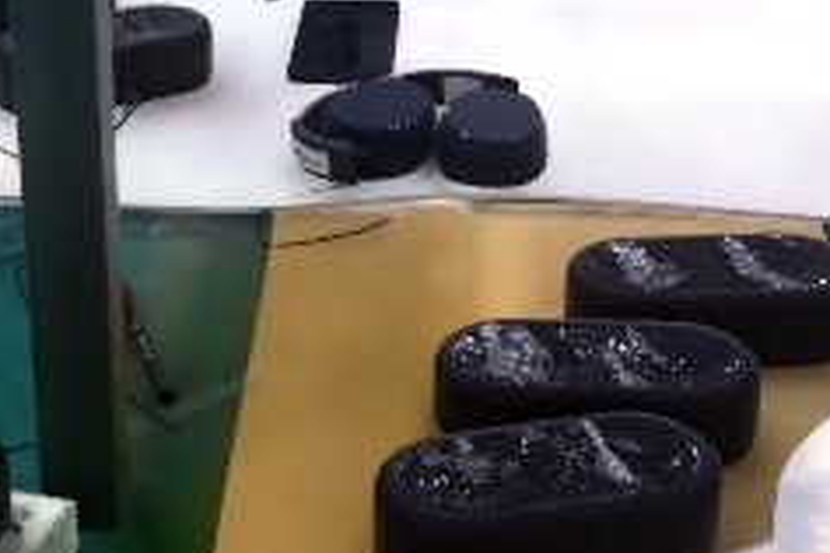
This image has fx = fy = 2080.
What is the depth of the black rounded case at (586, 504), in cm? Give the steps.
True size ≈ 16.5 cm
Endpoints: (371, 534), (721, 486)
Size in the image = √((721 - 371)² + (534 - 486)²) = 353 px
Distance from the camera = focal length · true size / size in the image = 2080 · 16.5 / 353 = 97.2 cm
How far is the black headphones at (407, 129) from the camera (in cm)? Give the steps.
True size ≈ 17.1 cm
Endpoints: (290, 129), (546, 129)
Size in the image = 546 - 290 = 256 px
Distance from the camera = focal length · true size / size in the image = 2080 · 17.1 / 256 = 138.9 cm
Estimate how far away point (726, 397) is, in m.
1.045
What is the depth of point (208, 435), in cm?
110.6
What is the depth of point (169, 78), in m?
1.524
